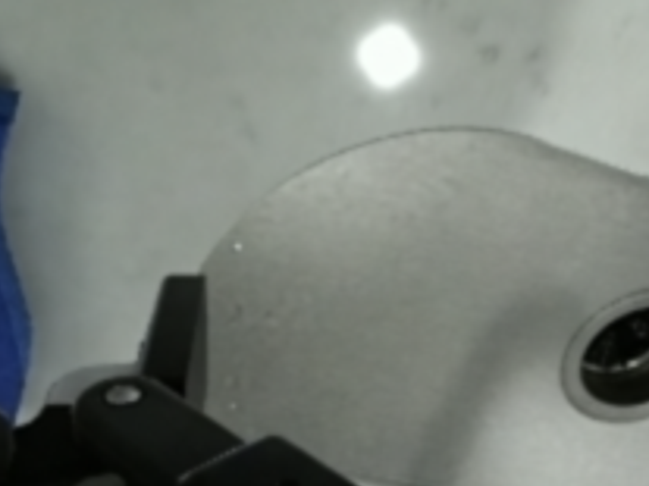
What's the camera's distance to the surface at (584, 330)?
Answer:
~64.0cm
Check whether the distance from the camera to the surface at (249, 199) is below 50cm.
Answer:
yes
Along the viewing direction, how far away is the surface at (315, 39)?
Answer:
~24.8cm
Please compute the straight-line distance between the surface at (158, 255) and the surface at (199, 255).
Answer:
~1.2cm
